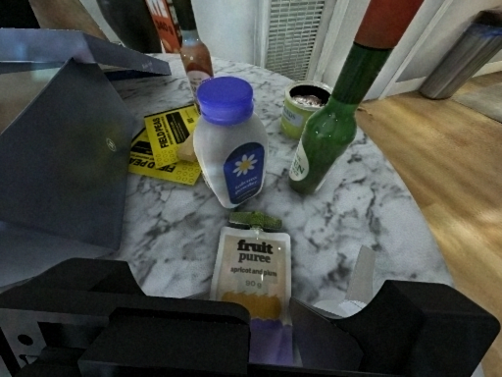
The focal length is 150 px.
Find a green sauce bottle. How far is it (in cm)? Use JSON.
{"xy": [315, 154], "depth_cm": 15.5}
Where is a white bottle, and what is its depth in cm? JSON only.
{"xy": [231, 146], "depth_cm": 12.0}
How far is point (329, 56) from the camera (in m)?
1.210
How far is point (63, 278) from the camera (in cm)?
4.0
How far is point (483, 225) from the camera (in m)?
0.962
